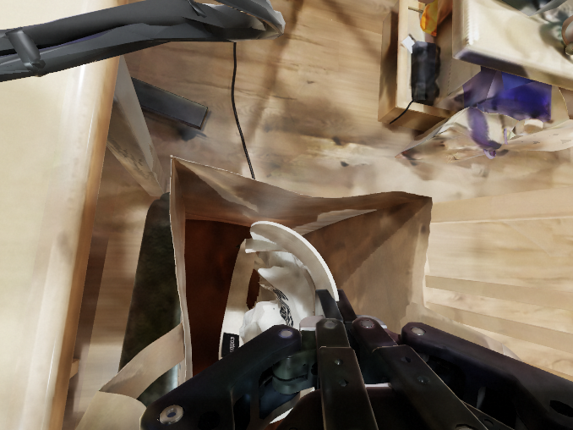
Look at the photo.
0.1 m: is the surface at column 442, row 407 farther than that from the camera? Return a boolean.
false
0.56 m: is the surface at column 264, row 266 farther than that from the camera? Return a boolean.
false
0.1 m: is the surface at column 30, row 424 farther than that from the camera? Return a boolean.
true
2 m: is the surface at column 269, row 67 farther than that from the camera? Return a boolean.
false
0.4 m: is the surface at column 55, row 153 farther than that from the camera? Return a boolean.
false
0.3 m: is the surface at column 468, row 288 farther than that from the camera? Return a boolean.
true
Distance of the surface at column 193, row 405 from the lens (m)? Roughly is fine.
Seen from the camera, the surface at column 193, row 405 lies at a depth of 0.08 m.
